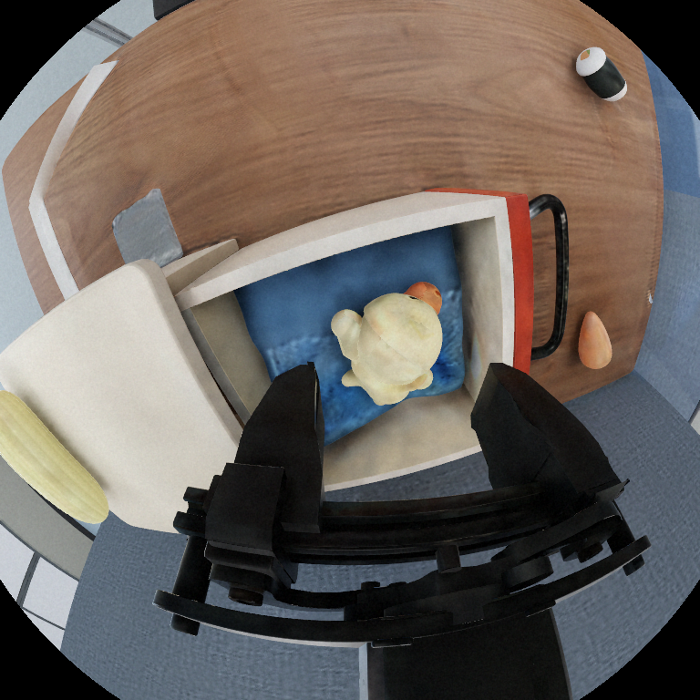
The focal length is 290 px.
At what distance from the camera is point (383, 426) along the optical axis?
157mm

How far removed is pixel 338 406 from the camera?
141 mm

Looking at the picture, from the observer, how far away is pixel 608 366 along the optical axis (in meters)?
0.223

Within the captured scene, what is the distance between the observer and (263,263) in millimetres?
78

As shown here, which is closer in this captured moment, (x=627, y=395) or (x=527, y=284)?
(x=527, y=284)

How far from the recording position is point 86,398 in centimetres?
8.0

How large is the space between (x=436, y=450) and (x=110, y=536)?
378 mm

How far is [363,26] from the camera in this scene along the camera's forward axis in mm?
89

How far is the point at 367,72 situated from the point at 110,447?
23.2cm

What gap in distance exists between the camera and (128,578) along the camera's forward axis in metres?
0.163

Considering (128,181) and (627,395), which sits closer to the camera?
(128,181)

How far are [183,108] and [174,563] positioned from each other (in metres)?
0.360

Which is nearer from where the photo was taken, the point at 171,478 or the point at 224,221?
the point at 171,478

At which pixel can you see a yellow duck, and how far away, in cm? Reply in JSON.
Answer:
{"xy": [399, 365], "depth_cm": 9.8}

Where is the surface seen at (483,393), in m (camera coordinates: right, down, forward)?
(0.040, 0.013, 0.079)

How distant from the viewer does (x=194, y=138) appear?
4.64 inches

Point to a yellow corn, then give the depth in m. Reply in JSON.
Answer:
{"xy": [86, 501], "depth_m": 0.090}

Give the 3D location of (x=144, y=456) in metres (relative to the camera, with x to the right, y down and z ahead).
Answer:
(-0.089, 0.046, 0.097)

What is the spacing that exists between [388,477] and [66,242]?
278mm
